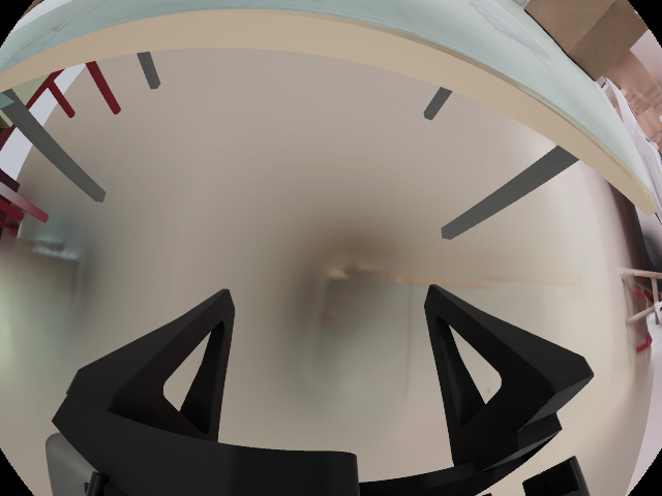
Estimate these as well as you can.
1. Give me the depth of pixel x=490, y=359.
A) 0.03m
B) 0.06m
B)
2. What's the camera depth reading for pixel x=187, y=353?
A) 0.07m
B) 0.04m
C) 0.02m
D) 0.03m
A)
3. What's the depth of pixel x=485, y=409 in this frame?
A) 0.04m
B) 0.06m
B)
4. How far does the camera sit from pixel x=185, y=414?
A) 0.12m
B) 0.08m
C) 0.17m
B)
5. Measured from the camera, is pixel x=438, y=330 farther than pixel x=199, y=317?
A) Yes
B) No
A)
6. What's the z-distance of pixel x=447, y=312 from the camera?
A) 0.14m
B) 0.06m
C) 0.09m
D) 0.04m
C)
7. Now find how far pixel x=438, y=330 is from pixel x=199, y=317.
A) 0.09m
B) 0.18m
C) 0.05m
A)
